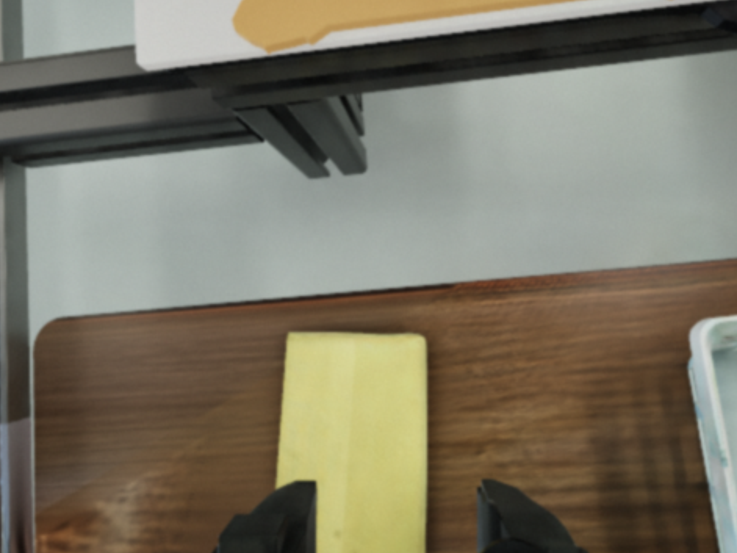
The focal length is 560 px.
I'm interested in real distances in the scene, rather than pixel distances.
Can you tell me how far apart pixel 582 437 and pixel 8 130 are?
0.284 meters

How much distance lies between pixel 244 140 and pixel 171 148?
0.119 feet

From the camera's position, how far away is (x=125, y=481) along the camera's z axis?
0.271m

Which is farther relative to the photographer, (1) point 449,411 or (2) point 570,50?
(1) point 449,411

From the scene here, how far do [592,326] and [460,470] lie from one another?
0.086 meters

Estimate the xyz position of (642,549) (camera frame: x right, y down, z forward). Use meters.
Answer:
(0.116, 0.114, 0.239)

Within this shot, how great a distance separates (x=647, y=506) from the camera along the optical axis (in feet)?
0.786

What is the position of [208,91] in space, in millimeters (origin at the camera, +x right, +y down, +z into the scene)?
(-67, -79, 234)

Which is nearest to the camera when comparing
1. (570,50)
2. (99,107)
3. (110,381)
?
(570,50)

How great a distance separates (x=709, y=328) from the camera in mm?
177

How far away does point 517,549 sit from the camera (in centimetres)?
12.6

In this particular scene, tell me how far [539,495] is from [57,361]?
0.232 meters

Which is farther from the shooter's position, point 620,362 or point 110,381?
point 110,381

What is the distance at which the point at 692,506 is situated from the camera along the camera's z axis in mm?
237

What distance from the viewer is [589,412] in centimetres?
24.4

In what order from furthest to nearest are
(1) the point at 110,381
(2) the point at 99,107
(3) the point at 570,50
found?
(1) the point at 110,381 > (2) the point at 99,107 > (3) the point at 570,50

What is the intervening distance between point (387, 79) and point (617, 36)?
8.0 cm

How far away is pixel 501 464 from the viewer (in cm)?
24.8

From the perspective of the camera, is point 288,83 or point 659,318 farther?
point 659,318

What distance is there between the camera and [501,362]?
0.250 meters

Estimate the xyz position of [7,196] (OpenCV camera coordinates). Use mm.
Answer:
(-173, -39, 272)

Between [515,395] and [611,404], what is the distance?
0.134 feet

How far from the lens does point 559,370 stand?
0.808ft
